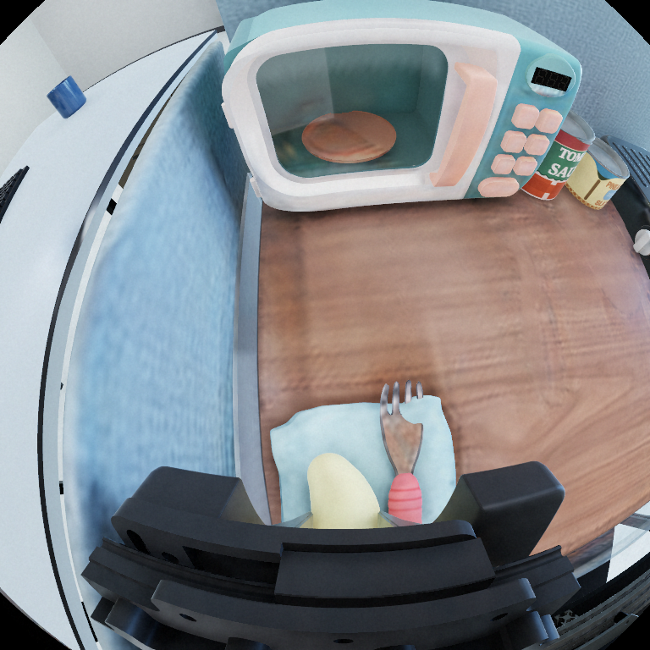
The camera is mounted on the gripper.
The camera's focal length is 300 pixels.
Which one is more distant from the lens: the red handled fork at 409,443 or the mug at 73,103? mug
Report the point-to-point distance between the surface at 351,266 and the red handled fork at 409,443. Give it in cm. 12.3
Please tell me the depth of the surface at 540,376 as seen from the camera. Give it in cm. 16.5
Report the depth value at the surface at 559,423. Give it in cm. 15.2
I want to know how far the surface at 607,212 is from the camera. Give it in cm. 20.2
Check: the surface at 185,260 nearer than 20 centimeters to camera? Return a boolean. True
